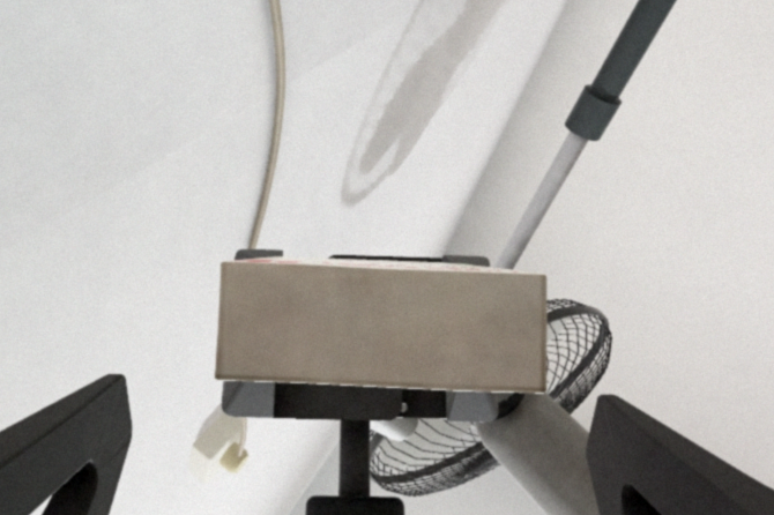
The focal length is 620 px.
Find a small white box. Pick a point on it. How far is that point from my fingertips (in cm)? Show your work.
Where the fingertips would meet: at (359, 412), depth: about 11.2 cm
Small white box: at (258, 341), depth: about 12.2 cm
Forward = object depth - fingertip depth = 12.2 - 11.2 = 1.0 cm
Right of the fingertips: about -2.0 cm
Down from the fingertips: about -1.0 cm
Total distance = sqrt(forward^2 + right^2 + down^2) = sqrt(1.0^2 + (-2.0)^2 + (-1.0)^2) = 2.4 cm
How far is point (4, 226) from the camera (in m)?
0.325
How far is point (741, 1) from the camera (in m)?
1.652
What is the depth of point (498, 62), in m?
1.375
